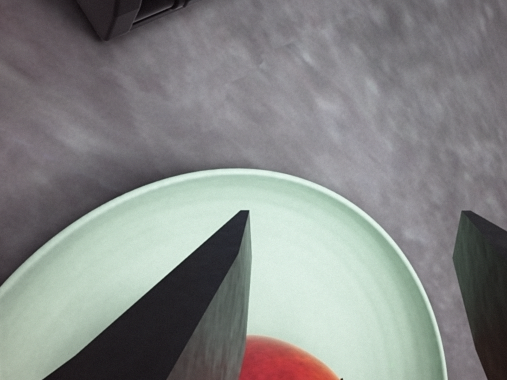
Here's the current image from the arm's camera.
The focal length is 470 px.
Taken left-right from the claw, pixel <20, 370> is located 0.103 m left.
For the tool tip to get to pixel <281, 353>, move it 0.015 m left, 0.075 m down and 0.041 m forward.
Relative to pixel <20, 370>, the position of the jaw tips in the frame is higher.
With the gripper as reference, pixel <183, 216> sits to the left.
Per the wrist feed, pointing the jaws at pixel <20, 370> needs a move down.
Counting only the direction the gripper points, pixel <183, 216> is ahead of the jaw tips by 0.092 m.
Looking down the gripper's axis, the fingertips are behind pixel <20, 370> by 0.043 m.
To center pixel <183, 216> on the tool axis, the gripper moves 0.055 m left and 0.057 m down.
